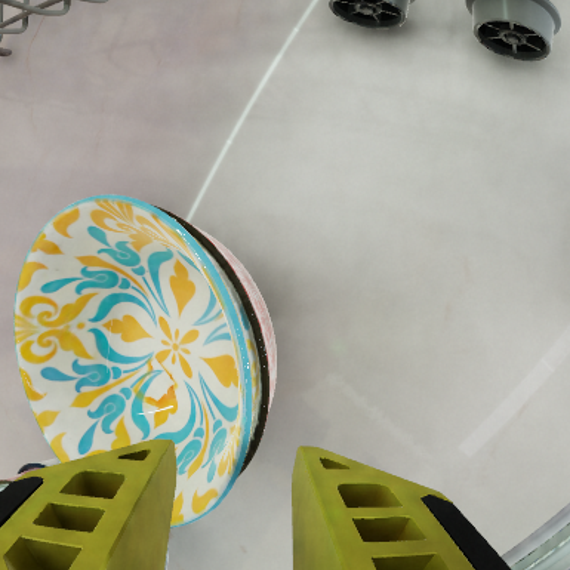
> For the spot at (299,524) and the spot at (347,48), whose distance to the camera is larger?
spot at (347,48)
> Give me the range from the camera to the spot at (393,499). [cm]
6.5
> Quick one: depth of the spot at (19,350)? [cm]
14.6
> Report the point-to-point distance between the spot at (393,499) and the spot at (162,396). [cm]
13.0
